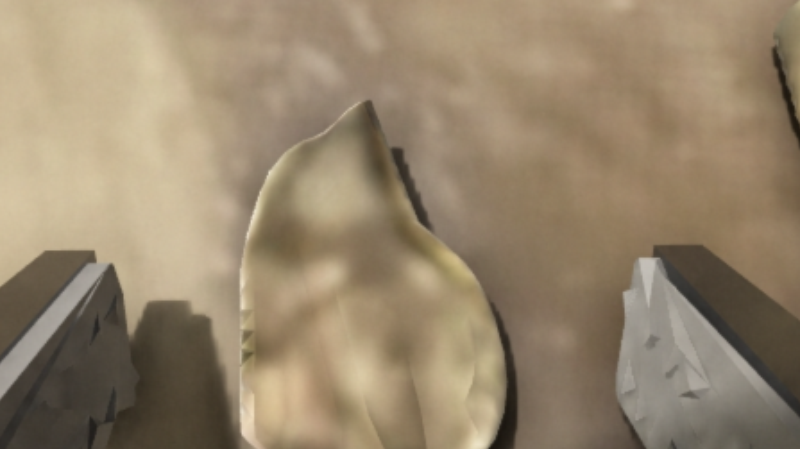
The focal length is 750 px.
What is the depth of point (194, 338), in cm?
8.0
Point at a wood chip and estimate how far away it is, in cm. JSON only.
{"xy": [337, 349], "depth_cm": 6.9}
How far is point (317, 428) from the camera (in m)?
0.070
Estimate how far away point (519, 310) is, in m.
0.082
